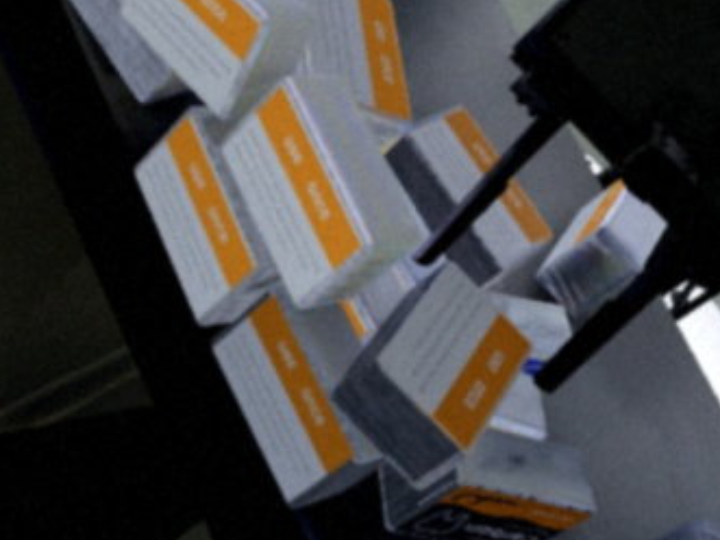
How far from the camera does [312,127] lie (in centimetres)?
63.7

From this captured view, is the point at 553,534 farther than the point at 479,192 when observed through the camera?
Yes

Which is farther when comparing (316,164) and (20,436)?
(20,436)

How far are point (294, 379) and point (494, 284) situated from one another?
16.8 centimetres

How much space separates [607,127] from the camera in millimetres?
674

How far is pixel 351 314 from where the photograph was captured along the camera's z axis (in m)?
0.690

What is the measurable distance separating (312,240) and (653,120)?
158 millimetres

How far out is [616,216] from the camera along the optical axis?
85.0cm

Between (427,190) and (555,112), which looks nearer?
(555,112)

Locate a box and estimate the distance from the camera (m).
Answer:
(444, 362), 0.645 m

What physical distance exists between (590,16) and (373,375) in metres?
0.185

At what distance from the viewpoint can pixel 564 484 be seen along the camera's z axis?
0.706m

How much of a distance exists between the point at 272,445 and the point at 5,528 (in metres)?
0.434

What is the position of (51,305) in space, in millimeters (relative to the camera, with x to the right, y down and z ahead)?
(-183, 21, 901)

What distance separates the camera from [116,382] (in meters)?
1.082

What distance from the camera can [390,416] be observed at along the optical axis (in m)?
0.629

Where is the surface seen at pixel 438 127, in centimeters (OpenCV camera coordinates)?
(4.0, -7.2, 77.0)

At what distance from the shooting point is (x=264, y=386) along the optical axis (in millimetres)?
673
